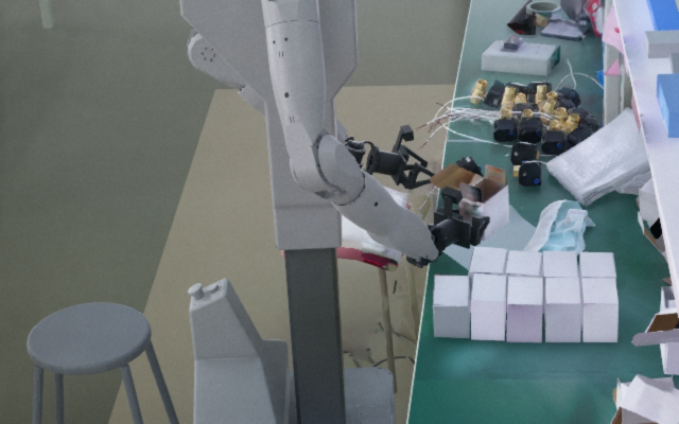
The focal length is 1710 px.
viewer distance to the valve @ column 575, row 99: 4.68 m
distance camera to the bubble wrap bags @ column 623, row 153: 4.27 m
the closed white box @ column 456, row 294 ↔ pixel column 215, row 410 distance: 0.79 m
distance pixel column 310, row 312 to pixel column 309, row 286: 0.07 m
